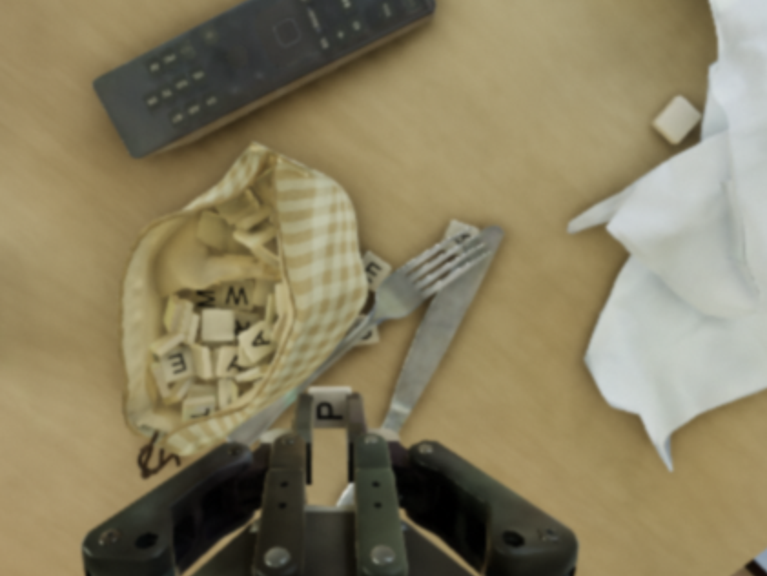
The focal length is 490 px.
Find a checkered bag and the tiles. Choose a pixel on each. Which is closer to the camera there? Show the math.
Checkered bag: pixel (319, 281), depth ≈ 25.8 cm
Tiles: pixel (255, 339), depth ≈ 28.8 cm
Comparison: 25.8 < 28.8
Closer: checkered bag
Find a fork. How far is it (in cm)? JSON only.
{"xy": [387, 305], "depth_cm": 30.6}
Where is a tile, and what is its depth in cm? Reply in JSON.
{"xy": [327, 412], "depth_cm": 21.4}
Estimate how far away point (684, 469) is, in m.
0.343
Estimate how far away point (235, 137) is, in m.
0.284
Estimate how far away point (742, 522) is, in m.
0.355
